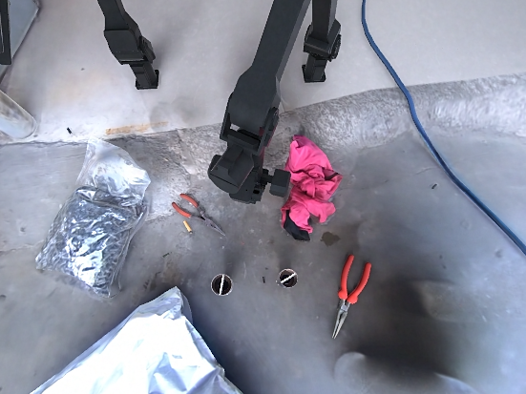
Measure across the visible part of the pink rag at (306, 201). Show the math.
Actual span ≈ 24.2 cm
Opposite edges: (298, 240), (319, 148)
Span in pixels = √((319 - 298)² + (240 - 148)²) = 94 px
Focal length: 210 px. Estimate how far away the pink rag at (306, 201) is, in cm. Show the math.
Distance from the camera = focal length · actual span / span in pixels = 210 · 24.2 / 94 = 54.1 cm
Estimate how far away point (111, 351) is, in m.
0.378
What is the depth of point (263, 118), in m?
0.314
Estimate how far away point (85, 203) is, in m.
0.459
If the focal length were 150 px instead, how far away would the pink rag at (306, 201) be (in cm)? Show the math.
Distance from the camera = focal length · actual span / span in pixels = 150 · 24.2 / 94 = 38.6 cm
